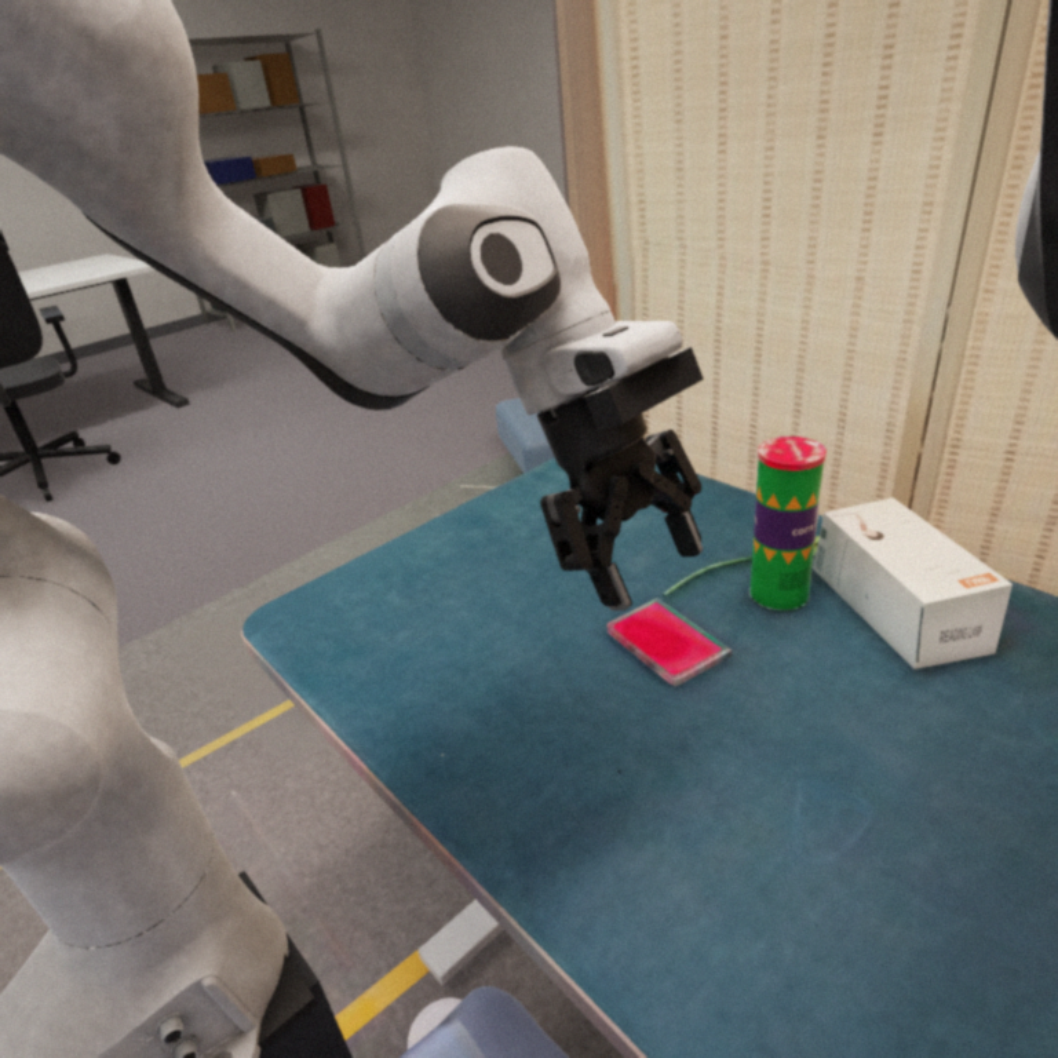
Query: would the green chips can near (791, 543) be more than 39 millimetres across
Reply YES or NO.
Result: YES
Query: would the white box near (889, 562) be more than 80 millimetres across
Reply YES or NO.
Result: YES
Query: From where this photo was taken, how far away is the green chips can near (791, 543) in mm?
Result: 875 millimetres
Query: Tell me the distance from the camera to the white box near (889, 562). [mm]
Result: 842 millimetres
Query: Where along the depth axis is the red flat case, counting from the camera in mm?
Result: 914 millimetres
